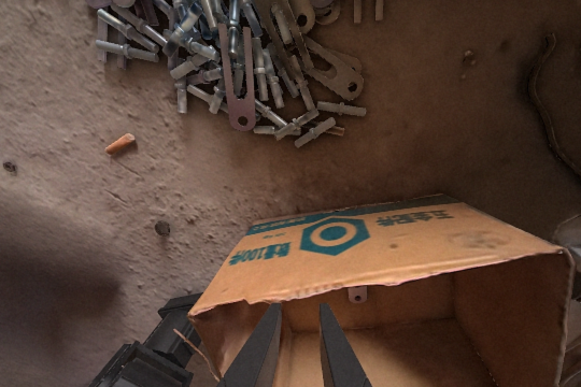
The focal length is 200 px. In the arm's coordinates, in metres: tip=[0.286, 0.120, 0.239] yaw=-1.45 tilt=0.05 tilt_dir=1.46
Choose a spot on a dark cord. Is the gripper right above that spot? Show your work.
Dark cord: at (532, 92)
Where the gripper would land: (313, 192)
Gap right in the picture ≈ 0.213 m
Gap up in the picture ≈ 0.109 m
Picture right, in the arm's axes = (cos(yaw), sin(yaw)) = (cos(-1.45), sin(-1.45)) = (0.121, -0.993)
Picture up, in the arm's axes = (-sin(yaw), cos(yaw)) = (0.993, 0.121)
Move = gap right × picture right + gap up × picture up = 0.213 × (0.121, -0.993) + 0.109 × (0.993, 0.121) = (0.134, -0.198) m
New position = tip + move = (0.286, 0.120) + (0.134, -0.198) = (0.420, -0.078) m
Distance to move = √(0.134² + (-0.198)²) = 0.239 m
Lined up (within 0.02 m)? 0.239 ≥ 0.02, so no
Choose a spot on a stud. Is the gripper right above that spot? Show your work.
Stud: at (329, 108)
Where the gripper would land: (313, 192)
Gap right in the picture ≈ 0.017 m
Gap up in the picture ≈ 0.097 m
Picture right, in the arm's axes = (cos(yaw), sin(yaw)) = (cos(-1.45), sin(-1.45)) = (0.121, -0.993)
Picture up, in the arm's axes = (-sin(yaw), cos(yaw)) = (0.993, 0.121)
Move = gap right × picture right + gap up × picture up = 0.017 × (0.121, -0.993) + 0.097 × (0.993, 0.121) = (0.098, -0.005) m
New position = tip + move = (0.286, 0.120) + (0.098, -0.005) = (0.384, 0.115) m
Distance to move = √(0.098² + (-0.005)²) = 0.098 m
Lined up (within 0.02 m)? 0.098 ≥ 0.02, so no
